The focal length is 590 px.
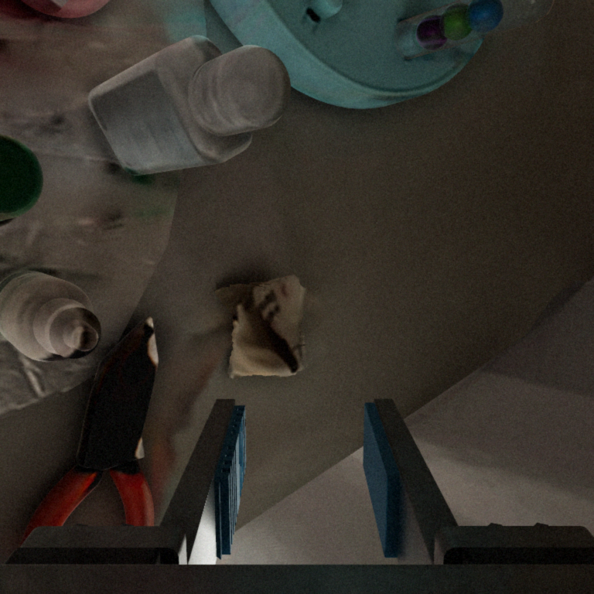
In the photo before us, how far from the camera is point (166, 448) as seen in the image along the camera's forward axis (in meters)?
0.244

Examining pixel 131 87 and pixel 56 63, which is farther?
pixel 56 63

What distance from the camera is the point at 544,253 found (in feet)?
1.287

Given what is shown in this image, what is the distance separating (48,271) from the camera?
20.7cm

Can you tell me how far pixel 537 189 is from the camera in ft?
1.246

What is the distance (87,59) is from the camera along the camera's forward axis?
207 mm

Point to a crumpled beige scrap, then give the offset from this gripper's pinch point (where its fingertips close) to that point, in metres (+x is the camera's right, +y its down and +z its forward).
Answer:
(265,343), offset (-0.016, -0.023, 0.070)

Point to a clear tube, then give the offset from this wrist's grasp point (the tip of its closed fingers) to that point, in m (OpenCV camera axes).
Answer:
[486,19], offset (0.070, -0.149, 0.043)

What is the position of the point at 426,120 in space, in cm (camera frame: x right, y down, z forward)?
(6.9, -9.4, 31.2)

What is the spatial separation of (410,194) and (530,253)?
4.70 inches

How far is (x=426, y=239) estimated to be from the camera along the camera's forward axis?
0.323 m

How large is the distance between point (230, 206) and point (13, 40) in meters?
0.097

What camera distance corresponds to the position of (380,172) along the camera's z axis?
297mm

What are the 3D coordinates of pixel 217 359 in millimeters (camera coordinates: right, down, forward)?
(-34, 27, 253)

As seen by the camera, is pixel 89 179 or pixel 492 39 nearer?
pixel 89 179

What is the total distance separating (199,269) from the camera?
0.243 m

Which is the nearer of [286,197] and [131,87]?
[131,87]

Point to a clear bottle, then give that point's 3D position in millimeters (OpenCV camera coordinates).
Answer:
[126, 103], at (-53, -61, 183)

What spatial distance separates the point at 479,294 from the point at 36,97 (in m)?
0.263

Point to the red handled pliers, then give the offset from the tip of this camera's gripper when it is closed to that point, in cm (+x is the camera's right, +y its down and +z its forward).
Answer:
(127, 375), offset (-6.5, -1.3, 3.6)

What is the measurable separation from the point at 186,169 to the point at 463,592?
0.193 metres
